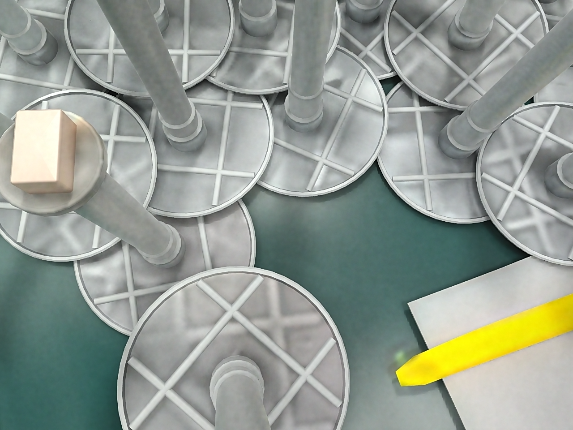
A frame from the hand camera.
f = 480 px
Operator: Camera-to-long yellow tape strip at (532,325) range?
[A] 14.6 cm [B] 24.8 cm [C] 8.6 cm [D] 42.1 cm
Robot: B
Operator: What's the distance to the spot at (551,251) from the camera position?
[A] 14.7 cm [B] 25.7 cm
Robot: B
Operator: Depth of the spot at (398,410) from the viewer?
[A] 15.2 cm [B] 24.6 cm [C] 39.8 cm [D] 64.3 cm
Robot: B
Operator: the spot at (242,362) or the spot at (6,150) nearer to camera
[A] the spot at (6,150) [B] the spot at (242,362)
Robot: A
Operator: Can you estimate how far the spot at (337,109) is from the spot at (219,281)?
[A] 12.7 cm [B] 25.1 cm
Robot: A
